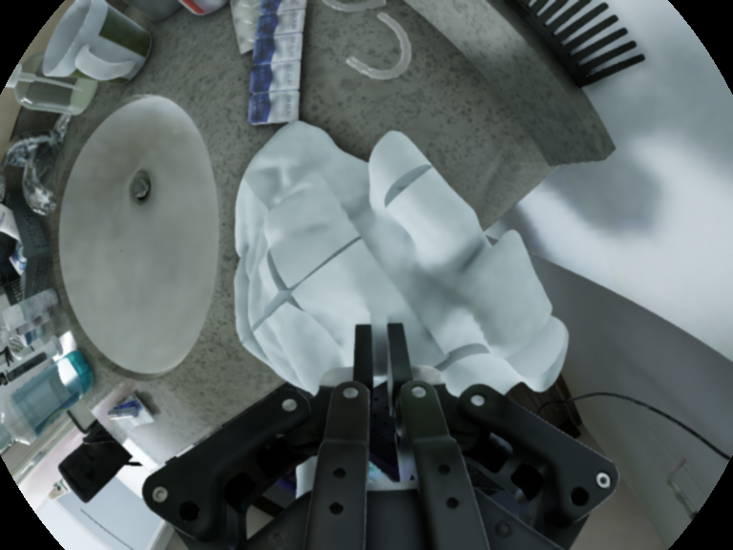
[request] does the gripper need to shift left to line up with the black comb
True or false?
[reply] false
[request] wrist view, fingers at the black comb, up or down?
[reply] up
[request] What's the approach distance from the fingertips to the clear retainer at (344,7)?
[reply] approx. 5.9 inches
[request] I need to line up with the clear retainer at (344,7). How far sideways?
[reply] 1.0 inches left
